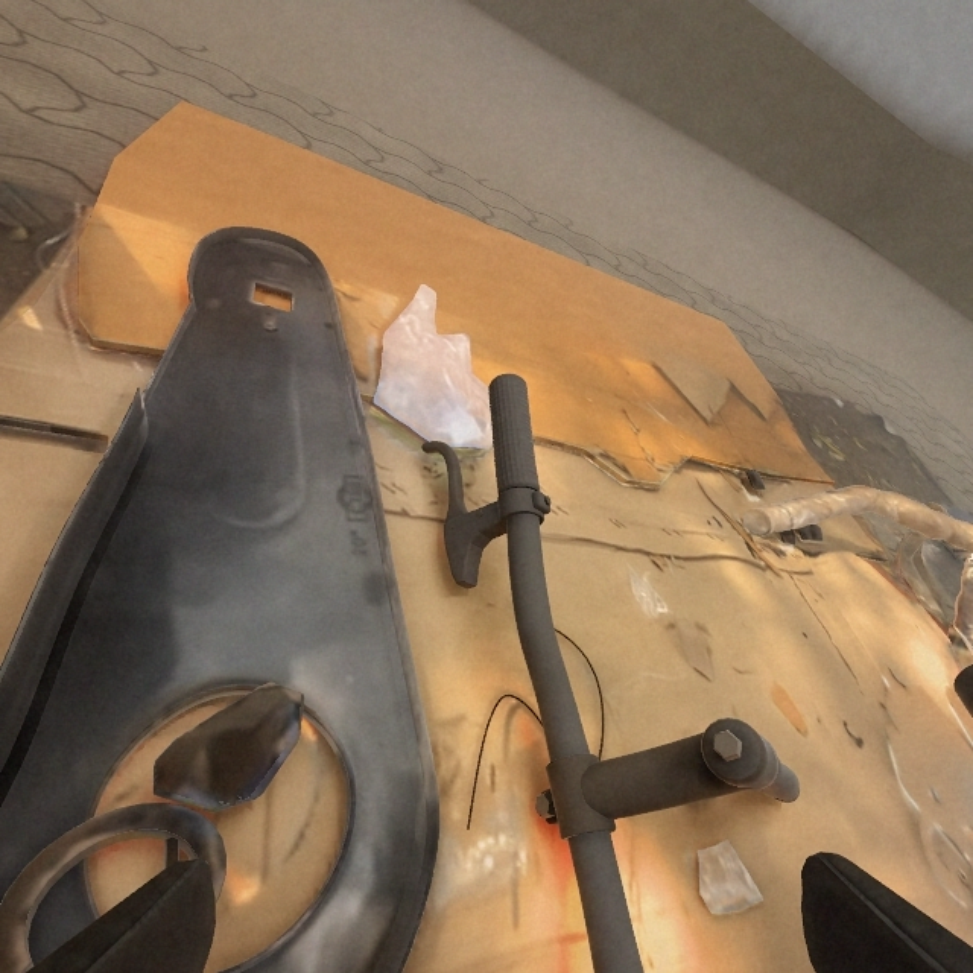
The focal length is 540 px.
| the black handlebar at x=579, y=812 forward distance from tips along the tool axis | 17.7 cm |
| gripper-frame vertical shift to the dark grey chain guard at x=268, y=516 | down: 2.6 cm |
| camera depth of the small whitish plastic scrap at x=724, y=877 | 34.7 cm |
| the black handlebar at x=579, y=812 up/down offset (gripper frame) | down: 16.3 cm |
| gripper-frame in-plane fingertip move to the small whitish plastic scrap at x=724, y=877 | right: 15.1 cm, then down: 24.9 cm |
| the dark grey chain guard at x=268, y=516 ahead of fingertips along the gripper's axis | 28.2 cm |
